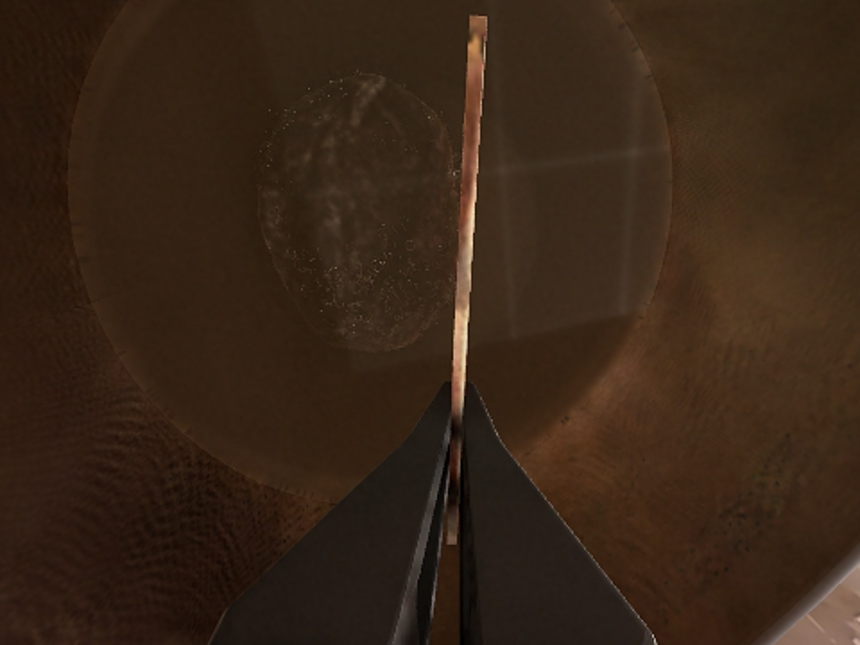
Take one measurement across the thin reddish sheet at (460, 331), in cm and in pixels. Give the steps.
True size ≈ 12.5 cm
Opposite edges: (449, 544), (478, 16)
Size in pixels = √((478 − 449)² + (544 − 16)²) = 529 px
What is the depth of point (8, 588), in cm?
7.6
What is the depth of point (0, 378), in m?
0.079
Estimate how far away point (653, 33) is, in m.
0.101
